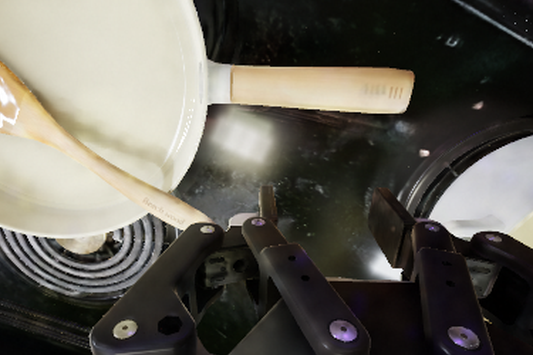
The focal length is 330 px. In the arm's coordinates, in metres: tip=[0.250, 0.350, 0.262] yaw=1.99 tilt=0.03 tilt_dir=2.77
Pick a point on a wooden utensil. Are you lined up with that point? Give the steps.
Wooden utensil: pixel (29, 119)
Where the gripper would land: (289, 128)
Offset right in the image ≈ -0.232 m
Offset up in the image ≈ 0.012 m
Image right, in the arm's axes = (cos(yaw), sin(yaw)) = (cos(1.99), sin(1.99)) = (-0.407, 0.913)
Image up, in the arm's axes = (-sin(yaw), cos(yaw)) = (-0.913, -0.407)
Move = offset right × image right + offset up × image up = -0.232 × (-0.407, 0.913) + 0.012 × (-0.913, -0.407) = (0.083, -0.217) m
Goal = tip + move = (0.250, 0.350) + (0.083, -0.217) = (0.333, 0.133) m
Distance to move = √(0.083² + (-0.217)²) = 0.232 m
Lined up (within 0.02 m)? 0.232 ≥ 0.02, so no
